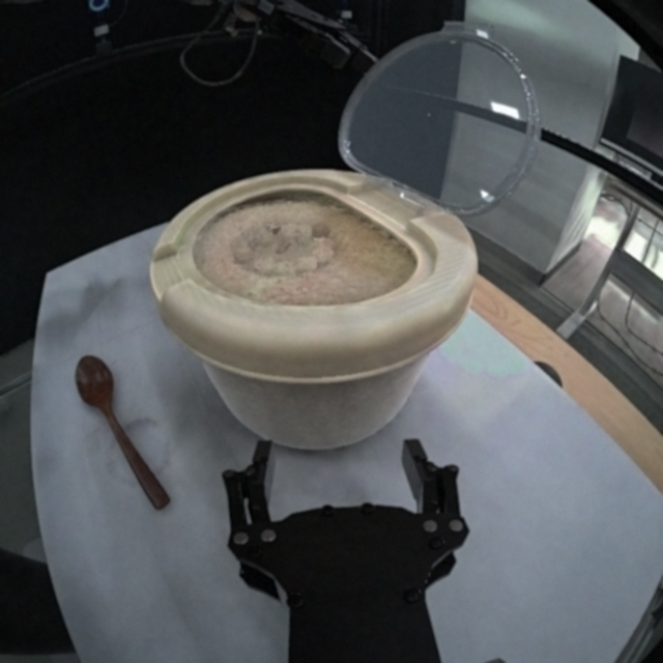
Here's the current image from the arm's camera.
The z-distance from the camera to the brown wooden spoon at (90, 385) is 26.7 cm.
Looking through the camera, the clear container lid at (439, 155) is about 18.0 cm away.
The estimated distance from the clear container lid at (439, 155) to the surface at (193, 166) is 134.1 cm.
